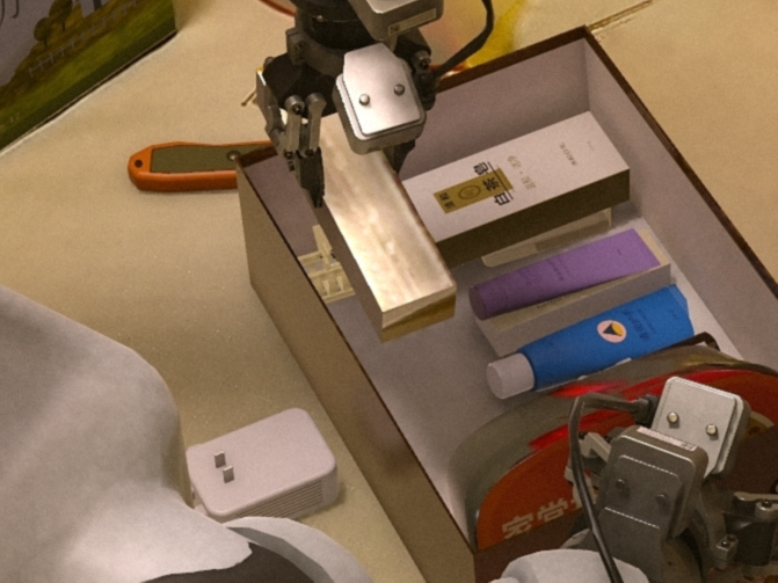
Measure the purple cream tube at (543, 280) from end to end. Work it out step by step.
Actual size ≈ 12.3 cm
Edges: (470, 305), (648, 246)
Apparent size = √((648 - 470)² + (305 - 246)²) = 188 px
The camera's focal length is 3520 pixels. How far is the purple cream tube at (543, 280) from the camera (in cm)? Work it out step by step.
Depth = focal length · actual size / apparent size = 3520 · 12.3 / 188 = 230.3 cm
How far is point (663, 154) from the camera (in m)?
2.153
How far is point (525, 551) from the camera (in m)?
1.956
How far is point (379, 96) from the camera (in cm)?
190.2
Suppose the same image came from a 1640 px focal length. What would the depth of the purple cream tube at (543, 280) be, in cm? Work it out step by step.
Depth = focal length · actual size / apparent size = 1640 · 12.3 / 188 = 107.3 cm
